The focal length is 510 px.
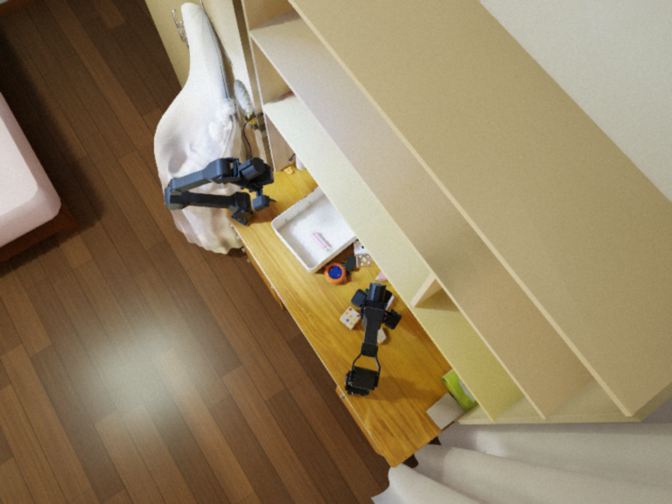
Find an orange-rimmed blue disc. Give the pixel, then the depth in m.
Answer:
[336,269], 1.961 m

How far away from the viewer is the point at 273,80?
5.256 feet

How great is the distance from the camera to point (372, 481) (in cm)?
243.8

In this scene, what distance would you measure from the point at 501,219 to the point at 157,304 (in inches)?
87.56

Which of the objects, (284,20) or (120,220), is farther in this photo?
(120,220)

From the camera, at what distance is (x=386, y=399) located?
1.843 metres

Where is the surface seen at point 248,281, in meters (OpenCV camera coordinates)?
(-0.472, 0.157, 2.743)

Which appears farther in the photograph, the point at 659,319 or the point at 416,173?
the point at 416,173

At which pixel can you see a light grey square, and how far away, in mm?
(445, 413), 1821 mm

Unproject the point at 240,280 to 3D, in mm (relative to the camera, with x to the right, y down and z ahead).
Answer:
(-514, 153, 2744)

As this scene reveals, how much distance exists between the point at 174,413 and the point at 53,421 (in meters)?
0.583

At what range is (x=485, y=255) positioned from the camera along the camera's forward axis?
1172 mm

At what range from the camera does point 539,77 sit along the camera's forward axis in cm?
95.8

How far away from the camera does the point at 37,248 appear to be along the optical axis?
277.7 cm

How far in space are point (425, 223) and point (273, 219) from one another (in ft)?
3.226

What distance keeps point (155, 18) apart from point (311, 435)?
7.137ft

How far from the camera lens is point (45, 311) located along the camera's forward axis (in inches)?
105.01

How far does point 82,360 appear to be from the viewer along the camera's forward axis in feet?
8.500

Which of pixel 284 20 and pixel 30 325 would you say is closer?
pixel 284 20
